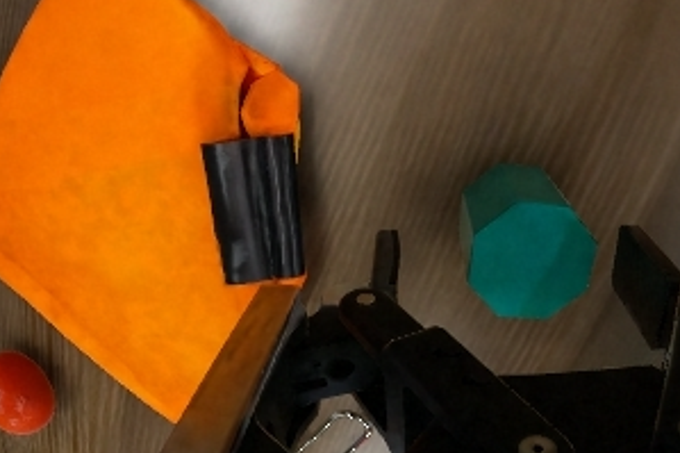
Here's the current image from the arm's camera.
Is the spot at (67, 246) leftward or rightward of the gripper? left
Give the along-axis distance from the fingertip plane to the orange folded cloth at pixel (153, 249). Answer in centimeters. 0.8 cm
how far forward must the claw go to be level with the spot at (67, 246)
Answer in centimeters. 1.0 cm
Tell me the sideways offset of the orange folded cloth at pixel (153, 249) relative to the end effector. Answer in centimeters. left by 12.2 cm
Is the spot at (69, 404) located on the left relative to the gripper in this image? yep
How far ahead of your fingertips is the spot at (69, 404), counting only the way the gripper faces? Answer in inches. 1.1 in
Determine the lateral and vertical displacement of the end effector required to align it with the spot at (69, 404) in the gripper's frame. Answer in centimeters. left by 20.8 cm and down by 10.6 cm
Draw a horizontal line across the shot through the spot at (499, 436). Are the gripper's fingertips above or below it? above
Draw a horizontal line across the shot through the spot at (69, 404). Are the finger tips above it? yep
